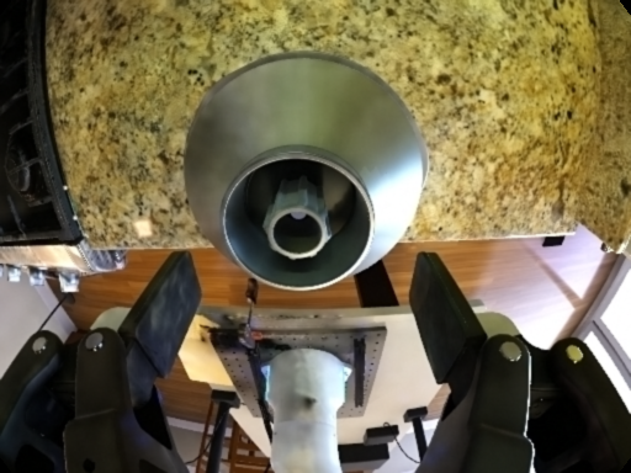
Estimate depth: the gas stovetop at (61, 203).
(A) 39.3 cm (B) 14.8 cm (C) 24.1 cm (D) 9.1 cm
=> (C)
Is distance camera to pixel (105, 123) smaller than 11 cm?
(A) No (B) Yes
=> (A)
Say whether pixel (353, 123) is located less than 20 cm from the camera that shot this.
(A) No (B) Yes
=> (B)
